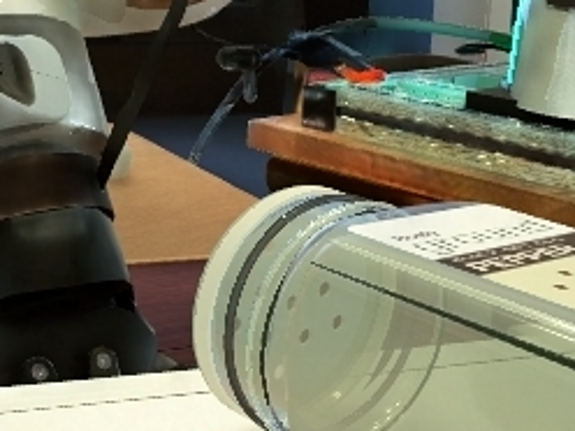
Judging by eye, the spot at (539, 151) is 0.982 m from the camera.
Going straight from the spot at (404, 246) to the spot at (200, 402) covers 0.066 m.
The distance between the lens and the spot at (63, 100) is 0.470 m.
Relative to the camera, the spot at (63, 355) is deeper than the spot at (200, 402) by 0.253 m.
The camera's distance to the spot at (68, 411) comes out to 0.215 m.
